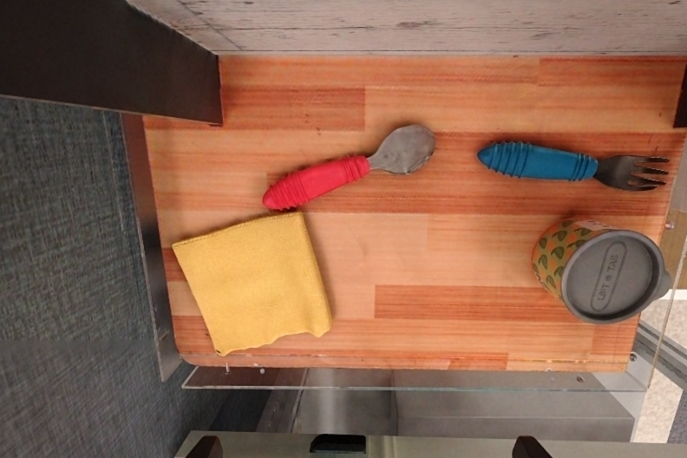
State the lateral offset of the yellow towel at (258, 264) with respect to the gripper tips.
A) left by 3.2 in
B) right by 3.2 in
A)
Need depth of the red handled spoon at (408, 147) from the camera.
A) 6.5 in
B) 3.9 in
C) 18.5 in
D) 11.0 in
D)
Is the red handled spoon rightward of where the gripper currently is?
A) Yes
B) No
A)
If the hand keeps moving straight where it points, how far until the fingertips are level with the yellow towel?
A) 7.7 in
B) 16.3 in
A)
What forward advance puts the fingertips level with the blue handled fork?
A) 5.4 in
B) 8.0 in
B)
